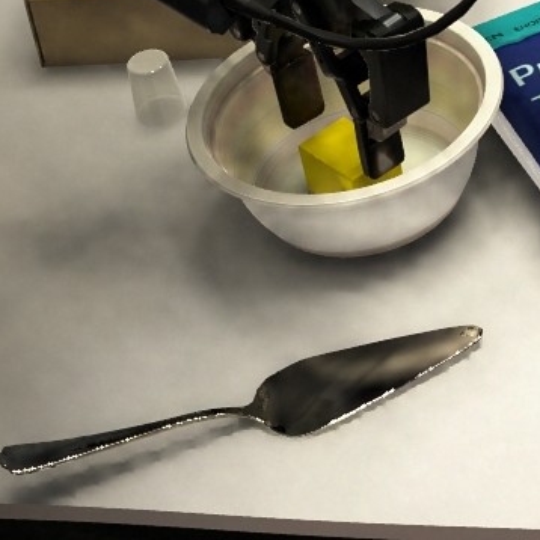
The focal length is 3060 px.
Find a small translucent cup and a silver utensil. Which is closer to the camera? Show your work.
Small translucent cup: at (162, 92), depth ≈ 157.2 cm
Silver utensil: at (373, 374), depth ≈ 140.1 cm
Depths: 140.1 < 157.2
Closer: silver utensil
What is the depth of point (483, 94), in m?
1.472
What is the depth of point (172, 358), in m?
1.439
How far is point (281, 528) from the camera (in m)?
1.348
